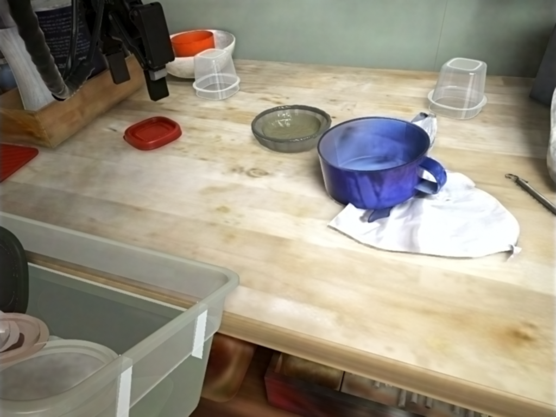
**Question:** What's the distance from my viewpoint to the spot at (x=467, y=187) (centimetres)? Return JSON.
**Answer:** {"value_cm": 41.0}

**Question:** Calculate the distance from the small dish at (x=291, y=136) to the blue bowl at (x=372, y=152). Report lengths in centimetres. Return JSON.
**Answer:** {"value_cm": 10.5}

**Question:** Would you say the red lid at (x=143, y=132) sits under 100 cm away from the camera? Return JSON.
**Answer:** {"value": true}

